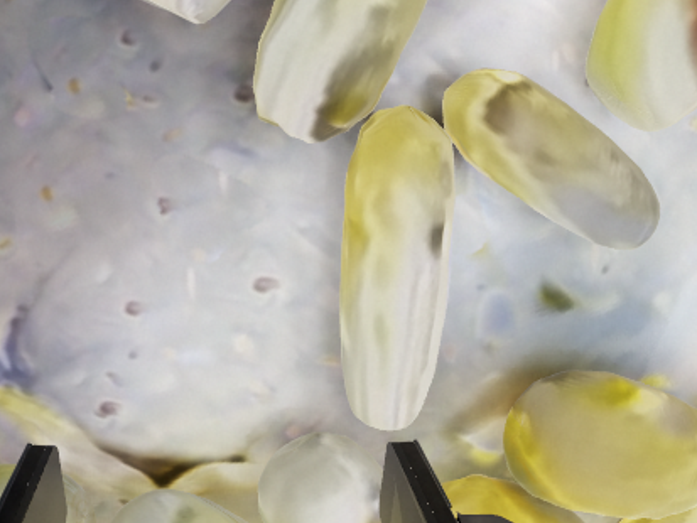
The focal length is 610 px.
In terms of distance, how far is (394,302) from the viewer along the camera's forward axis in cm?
22.3

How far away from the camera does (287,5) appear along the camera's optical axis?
19.7 centimetres

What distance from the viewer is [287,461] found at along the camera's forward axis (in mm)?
246

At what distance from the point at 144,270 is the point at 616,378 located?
0.715ft

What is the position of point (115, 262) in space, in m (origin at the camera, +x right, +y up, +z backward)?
(-0.099, -0.001, -0.246)

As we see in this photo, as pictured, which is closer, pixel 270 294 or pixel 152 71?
pixel 152 71

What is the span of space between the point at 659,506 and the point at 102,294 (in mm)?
277

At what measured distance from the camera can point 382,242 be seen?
0.717 feet

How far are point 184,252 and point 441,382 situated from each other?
133 mm

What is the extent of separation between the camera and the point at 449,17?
24.1cm

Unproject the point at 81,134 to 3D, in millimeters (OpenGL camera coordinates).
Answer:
(-109, 52, -230)

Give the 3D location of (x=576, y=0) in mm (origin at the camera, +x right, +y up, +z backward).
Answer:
(107, 113, -247)

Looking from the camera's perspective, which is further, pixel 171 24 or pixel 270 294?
pixel 270 294

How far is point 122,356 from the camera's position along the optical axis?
0.846 feet

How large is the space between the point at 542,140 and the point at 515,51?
0.176 feet

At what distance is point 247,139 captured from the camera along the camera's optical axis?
24.1cm

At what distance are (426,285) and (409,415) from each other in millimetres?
56

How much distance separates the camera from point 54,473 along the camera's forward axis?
0.12m

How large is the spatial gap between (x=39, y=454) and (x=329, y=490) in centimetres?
14.4

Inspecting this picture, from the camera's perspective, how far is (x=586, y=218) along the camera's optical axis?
0.780 ft
